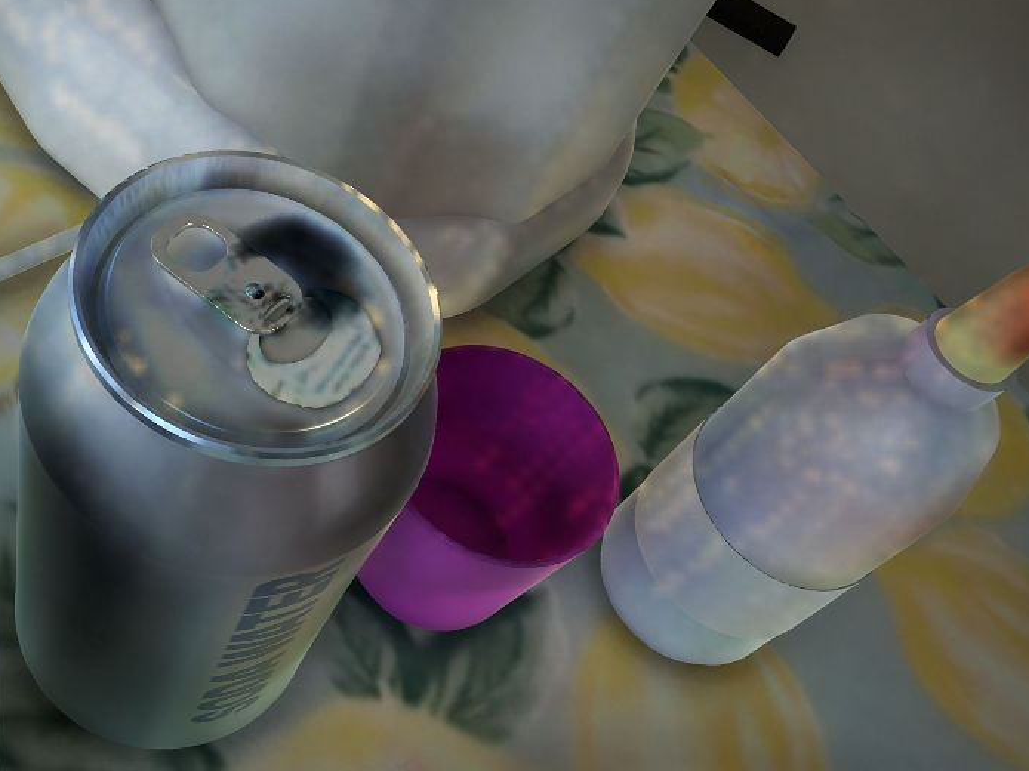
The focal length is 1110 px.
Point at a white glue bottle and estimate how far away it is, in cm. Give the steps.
Location: (786, 477)
Endpoints: (803, 336), (938, 525)
Size in the image = √((938 - 803)² + (525 - 336)²) = 232 px
Actual size ≈ 4.5 cm
Distance = focal length · actual size / size in the image = 1110 · 4.5 / 232 = 21.5 cm
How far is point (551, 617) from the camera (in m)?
0.279
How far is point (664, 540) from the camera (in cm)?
25.8
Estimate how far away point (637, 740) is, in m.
0.266
